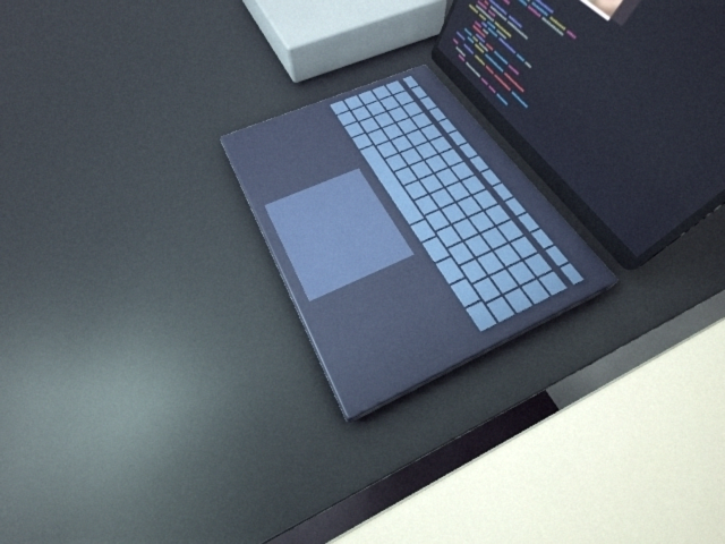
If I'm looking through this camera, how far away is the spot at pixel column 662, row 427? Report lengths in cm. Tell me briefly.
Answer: The spot at pixel column 662, row 427 sits about 18.1 cm away.
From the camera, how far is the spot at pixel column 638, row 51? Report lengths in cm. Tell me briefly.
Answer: Looks like 29.3 cm.
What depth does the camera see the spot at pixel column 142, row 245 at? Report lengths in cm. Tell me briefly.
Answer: 38.6 cm.
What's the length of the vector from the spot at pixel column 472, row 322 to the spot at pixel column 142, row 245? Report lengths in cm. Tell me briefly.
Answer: The distance is about 30.2 cm.
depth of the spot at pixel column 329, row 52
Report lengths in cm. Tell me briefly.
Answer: Looks like 47.2 cm.
